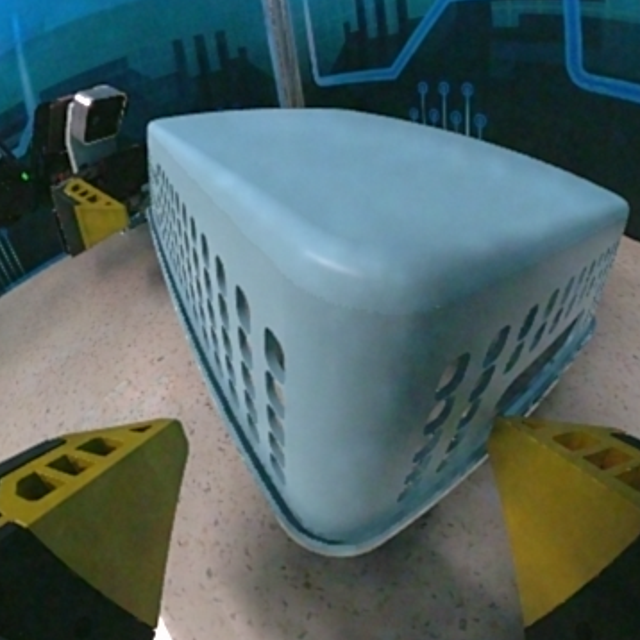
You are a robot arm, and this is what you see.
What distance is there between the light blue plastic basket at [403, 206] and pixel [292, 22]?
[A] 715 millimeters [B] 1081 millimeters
[A] 715 millimeters
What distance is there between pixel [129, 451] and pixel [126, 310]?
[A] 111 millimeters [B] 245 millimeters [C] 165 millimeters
[B] 245 millimeters
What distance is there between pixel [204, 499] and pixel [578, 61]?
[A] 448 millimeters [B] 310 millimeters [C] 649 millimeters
[A] 448 millimeters
